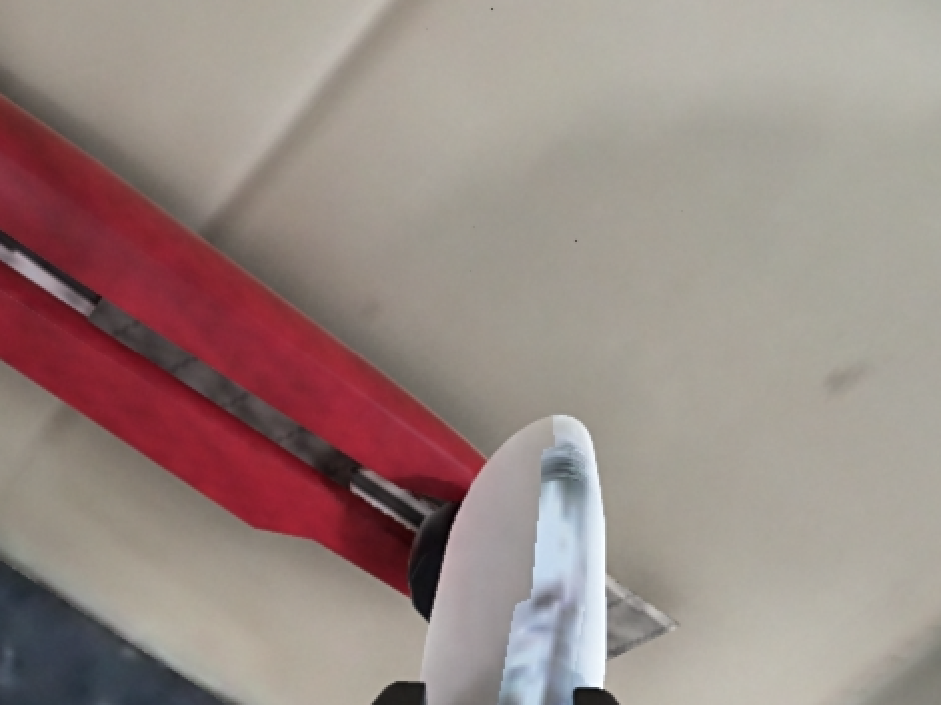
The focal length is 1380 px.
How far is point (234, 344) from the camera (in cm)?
18.7
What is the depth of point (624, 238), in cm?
19.5
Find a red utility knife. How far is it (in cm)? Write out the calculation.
Pixel: (252, 414)
Edges: (34, 383), (157, 203)
Size in the image = sqrt((157 - 34)**2 + (383 - 203)**2) = 218 px
Physical size ~ 3.0 cm
Depth = focal length * physical size / size in the image = 1380 * 3.0 / 218 = 19.0 cm
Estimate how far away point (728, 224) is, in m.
0.194
